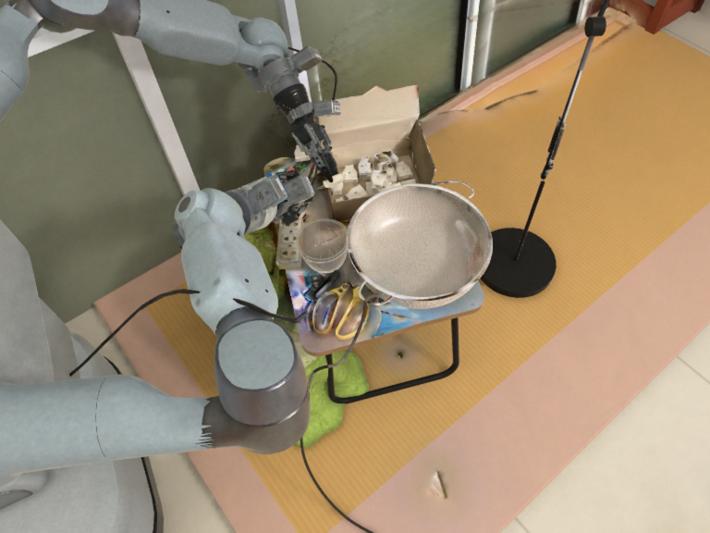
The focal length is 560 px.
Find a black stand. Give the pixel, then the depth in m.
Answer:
(530, 266), 1.496 m

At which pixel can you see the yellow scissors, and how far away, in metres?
(356,278), 1.147 metres

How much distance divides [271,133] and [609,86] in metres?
1.236

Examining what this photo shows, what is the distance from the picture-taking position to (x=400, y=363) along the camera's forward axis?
1382 mm

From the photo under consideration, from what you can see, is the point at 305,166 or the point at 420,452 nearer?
the point at 420,452

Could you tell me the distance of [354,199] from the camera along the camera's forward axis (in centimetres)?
119.9

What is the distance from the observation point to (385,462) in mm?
1249

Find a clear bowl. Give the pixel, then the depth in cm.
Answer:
(309, 243), 118.8 cm

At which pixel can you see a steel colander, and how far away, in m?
[399, 251], 1.179 m

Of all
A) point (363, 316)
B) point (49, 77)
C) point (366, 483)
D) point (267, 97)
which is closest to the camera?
point (363, 316)

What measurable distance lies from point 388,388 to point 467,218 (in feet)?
1.476

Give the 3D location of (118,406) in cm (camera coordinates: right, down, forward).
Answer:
(-23.4, 13.9, 56.8)

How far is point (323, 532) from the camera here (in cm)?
117.4

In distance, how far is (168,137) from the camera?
1.307 m

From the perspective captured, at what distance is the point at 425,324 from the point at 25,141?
34.14 inches

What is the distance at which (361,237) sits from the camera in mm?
1171

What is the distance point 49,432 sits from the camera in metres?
0.558

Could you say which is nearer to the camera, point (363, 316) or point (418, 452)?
point (363, 316)

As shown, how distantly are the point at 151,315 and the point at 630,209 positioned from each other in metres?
1.389

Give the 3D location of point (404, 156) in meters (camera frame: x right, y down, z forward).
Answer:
(0.120, -0.264, 1.347)

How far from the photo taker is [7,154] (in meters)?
1.131
